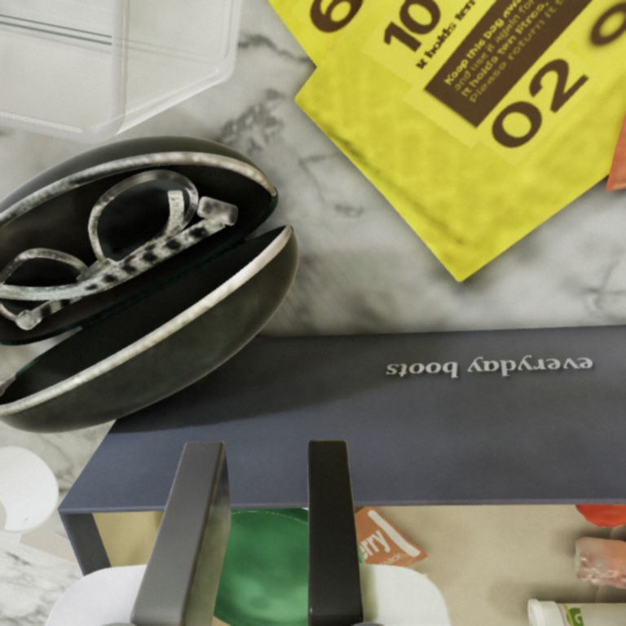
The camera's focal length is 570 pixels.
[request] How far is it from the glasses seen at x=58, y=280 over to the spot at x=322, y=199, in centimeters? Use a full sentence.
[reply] The 3D distance between the glasses seen at x=58, y=280 and the spot at x=322, y=199 comes to 12.8 cm.
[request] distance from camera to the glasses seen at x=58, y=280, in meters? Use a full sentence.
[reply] The glasses seen at x=58, y=280 appears at a camera distance of 0.264 m.
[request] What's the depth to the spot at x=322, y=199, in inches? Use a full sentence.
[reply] From the viewpoint of this photo, the spot at x=322, y=199 is 10.1 in away.
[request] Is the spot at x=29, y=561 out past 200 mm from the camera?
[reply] yes
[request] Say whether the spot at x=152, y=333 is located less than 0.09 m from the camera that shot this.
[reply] no
